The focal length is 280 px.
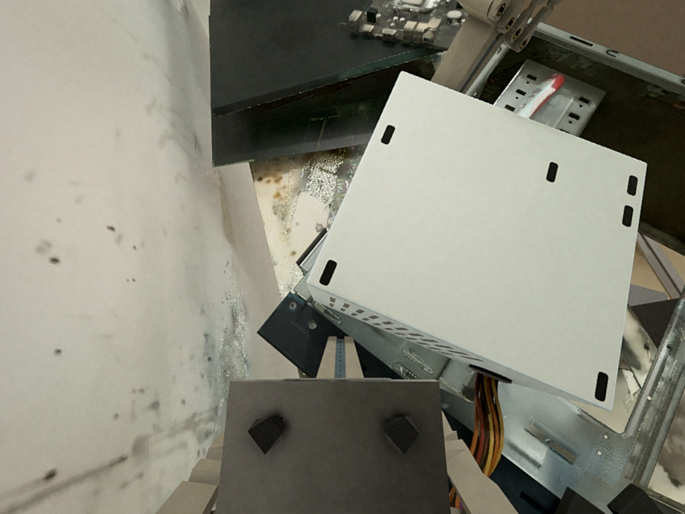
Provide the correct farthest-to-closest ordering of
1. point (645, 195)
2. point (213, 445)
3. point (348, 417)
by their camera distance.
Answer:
point (645, 195) → point (213, 445) → point (348, 417)

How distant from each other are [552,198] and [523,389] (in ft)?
0.93

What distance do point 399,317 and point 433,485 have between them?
10.0 cm

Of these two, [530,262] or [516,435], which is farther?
[516,435]

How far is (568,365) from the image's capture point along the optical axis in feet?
0.43

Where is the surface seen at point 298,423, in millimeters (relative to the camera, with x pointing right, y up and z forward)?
(-6, -21, 35)

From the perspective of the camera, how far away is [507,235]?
14.5cm

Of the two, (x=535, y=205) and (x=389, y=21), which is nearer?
(x=535, y=205)

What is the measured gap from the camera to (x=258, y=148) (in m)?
0.45

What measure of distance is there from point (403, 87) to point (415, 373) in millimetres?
189

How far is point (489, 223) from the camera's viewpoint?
14.6 cm

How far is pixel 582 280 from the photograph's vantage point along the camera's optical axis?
142 millimetres

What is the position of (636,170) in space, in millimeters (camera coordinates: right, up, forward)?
(165, 49, 160)

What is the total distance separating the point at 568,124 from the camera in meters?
0.30

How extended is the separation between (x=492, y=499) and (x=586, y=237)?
143mm

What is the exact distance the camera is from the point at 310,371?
198mm

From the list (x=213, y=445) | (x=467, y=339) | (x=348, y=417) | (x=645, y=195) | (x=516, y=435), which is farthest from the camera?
(x=645, y=195)

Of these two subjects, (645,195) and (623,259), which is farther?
(645,195)

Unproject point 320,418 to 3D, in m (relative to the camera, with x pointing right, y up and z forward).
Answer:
(-0.003, -0.020, 0.035)

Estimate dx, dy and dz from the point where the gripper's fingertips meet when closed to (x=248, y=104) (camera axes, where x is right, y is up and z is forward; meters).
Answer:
(-0.130, 0.268, 0.242)

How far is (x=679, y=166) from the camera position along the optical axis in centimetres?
32.0

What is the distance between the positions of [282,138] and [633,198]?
0.42m

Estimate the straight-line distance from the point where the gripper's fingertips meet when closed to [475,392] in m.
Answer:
0.09

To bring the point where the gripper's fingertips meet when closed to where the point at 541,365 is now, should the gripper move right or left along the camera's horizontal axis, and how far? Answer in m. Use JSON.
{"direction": "right", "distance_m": 0.092}

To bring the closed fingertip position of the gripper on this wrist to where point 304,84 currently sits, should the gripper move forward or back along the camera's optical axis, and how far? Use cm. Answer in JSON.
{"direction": "forward", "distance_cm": 23.6}

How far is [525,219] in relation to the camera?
0.486 ft

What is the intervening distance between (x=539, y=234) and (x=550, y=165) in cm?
4.2
